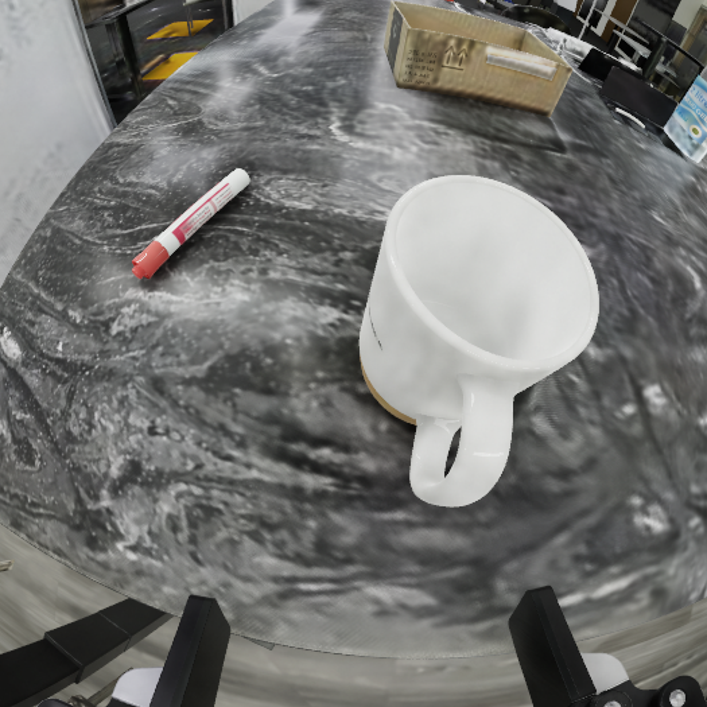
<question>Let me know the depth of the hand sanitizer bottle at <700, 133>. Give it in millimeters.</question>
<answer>Maybe 396 millimeters.</answer>
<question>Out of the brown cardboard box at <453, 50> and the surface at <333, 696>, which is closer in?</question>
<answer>The brown cardboard box at <453, 50>, I think.</answer>
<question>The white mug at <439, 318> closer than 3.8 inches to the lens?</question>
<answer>No.</answer>
